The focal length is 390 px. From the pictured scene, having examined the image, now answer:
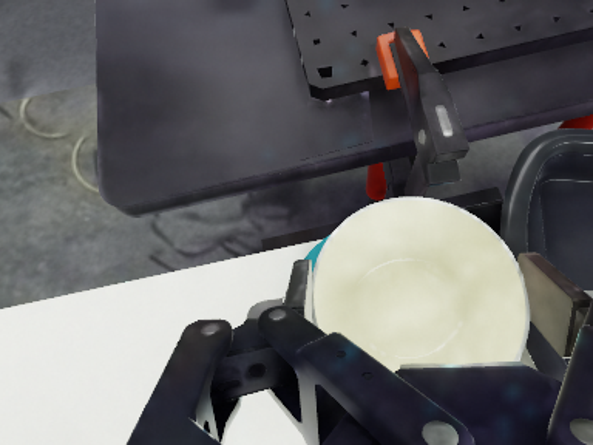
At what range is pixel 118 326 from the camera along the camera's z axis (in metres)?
0.231

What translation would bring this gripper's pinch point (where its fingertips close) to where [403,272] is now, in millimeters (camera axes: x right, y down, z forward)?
(3, 6, 18)

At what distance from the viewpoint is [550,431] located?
0.212 feet

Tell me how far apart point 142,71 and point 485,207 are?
247 mm

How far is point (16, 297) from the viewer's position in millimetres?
1109

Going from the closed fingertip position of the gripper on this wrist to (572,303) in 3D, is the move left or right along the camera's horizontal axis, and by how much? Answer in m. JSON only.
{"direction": "right", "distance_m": 0.035}

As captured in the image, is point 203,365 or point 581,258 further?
point 581,258

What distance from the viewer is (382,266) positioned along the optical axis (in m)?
0.183

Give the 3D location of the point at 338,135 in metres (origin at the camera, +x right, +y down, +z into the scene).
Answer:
(0.027, -0.054, 0.239)

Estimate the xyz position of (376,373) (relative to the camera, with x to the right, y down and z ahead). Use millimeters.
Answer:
(17, 32, 80)

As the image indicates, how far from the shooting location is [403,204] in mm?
163

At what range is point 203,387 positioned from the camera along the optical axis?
0.292 feet

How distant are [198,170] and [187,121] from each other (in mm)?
38

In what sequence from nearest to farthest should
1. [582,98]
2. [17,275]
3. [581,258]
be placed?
1. [581,258]
2. [582,98]
3. [17,275]

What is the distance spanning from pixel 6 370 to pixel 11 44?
170.9cm

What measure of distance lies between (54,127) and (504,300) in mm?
1499

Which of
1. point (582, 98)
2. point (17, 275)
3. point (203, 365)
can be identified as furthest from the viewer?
point (17, 275)

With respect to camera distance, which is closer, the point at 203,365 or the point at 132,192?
the point at 203,365

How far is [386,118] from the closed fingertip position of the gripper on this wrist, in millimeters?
114

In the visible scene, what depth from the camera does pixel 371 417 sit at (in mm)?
71

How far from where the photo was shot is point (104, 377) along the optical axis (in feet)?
0.727

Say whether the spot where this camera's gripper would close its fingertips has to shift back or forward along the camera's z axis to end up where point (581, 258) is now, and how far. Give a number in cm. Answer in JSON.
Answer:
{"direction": "forward", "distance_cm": 4.4}

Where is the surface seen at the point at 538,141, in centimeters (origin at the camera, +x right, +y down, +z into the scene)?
(13.7, -4.6, 21.0)

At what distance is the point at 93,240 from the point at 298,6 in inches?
42.29

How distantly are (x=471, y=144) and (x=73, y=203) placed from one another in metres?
1.203

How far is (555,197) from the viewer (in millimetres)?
224

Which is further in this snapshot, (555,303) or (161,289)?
(161,289)
